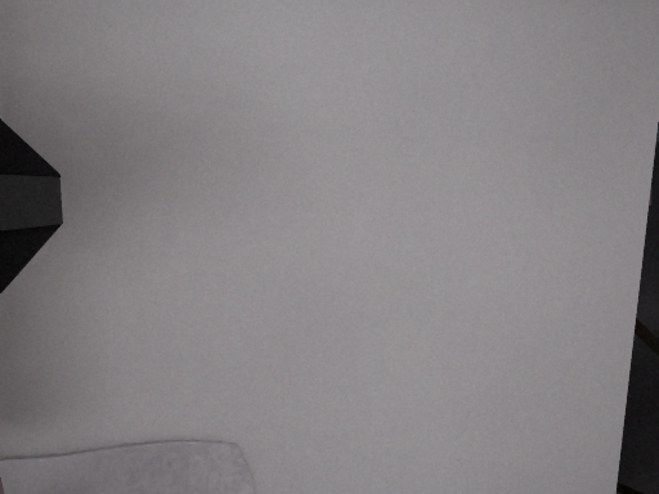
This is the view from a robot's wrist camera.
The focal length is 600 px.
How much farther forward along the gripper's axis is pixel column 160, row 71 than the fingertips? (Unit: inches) 6.4 in
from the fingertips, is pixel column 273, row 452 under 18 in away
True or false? True
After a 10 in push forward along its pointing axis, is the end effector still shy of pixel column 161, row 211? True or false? False
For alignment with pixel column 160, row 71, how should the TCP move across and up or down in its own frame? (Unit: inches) 0.5 in to the left, then 2.5 in up
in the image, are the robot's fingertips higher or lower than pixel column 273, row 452 Higher
